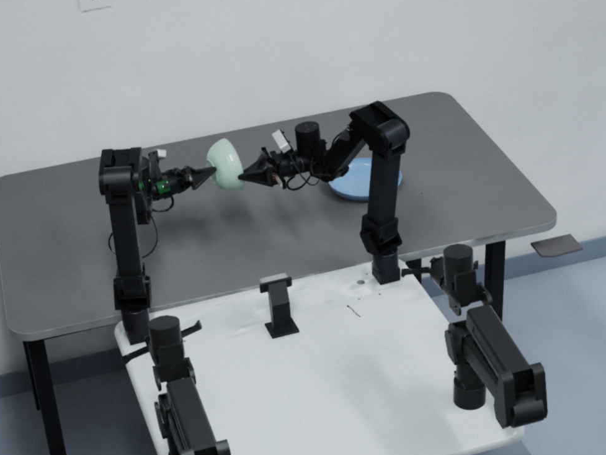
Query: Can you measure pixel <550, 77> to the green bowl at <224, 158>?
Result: 1.34 meters
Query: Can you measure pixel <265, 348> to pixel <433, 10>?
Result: 1.33 meters
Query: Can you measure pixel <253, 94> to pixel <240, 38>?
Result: 0.18 meters
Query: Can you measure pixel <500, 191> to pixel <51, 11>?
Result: 1.27 meters
